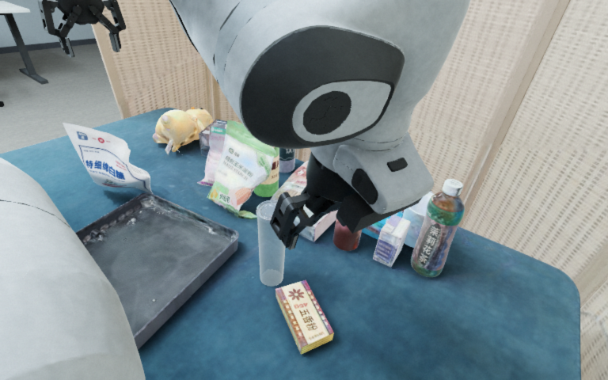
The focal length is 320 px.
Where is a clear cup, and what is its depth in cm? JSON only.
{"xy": [273, 276], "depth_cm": 57.2}
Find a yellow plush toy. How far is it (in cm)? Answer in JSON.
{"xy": [172, 130], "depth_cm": 93.3}
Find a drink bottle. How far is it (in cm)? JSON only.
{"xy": [442, 218], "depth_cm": 55.2}
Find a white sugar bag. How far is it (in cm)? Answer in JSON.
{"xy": [112, 168], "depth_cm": 68.6}
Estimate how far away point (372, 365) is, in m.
0.485
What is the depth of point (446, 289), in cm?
61.3
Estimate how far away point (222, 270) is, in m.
0.615
